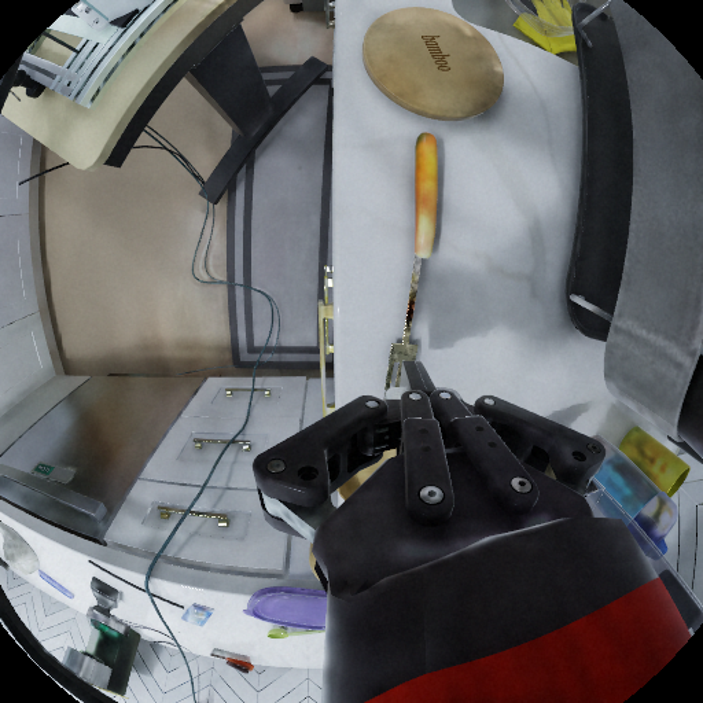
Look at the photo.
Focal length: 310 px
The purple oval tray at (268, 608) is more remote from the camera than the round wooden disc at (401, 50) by 22 cm.
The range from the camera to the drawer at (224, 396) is 94 cm.
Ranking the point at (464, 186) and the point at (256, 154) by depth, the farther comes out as the point at (256, 154).
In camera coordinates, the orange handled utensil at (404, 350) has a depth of 20 cm.
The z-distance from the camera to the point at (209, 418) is 81 cm.
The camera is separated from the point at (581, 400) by 24 cm.
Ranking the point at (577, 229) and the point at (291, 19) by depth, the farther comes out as the point at (291, 19).
